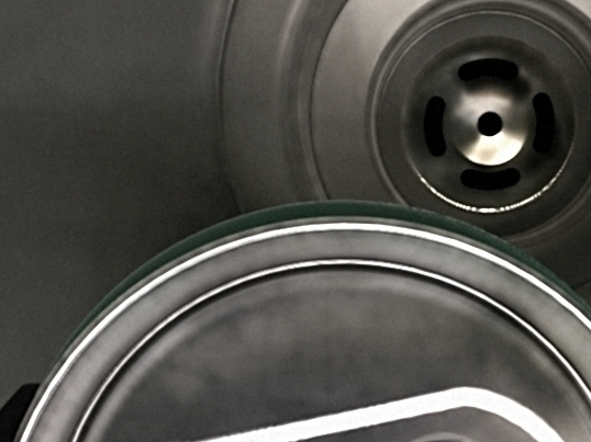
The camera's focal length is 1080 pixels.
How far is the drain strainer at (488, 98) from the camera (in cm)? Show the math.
Physical span: about 4.1 cm
Edges: (488, 35), (488, 213)
Span in the image = 213 - 35 = 178 px
Distance = focal length * physical span / span in the image = 1080 * 4.1 / 178 = 24.9 cm
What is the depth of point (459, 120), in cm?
25.0
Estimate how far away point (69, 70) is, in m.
0.201
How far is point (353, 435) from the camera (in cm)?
8.3
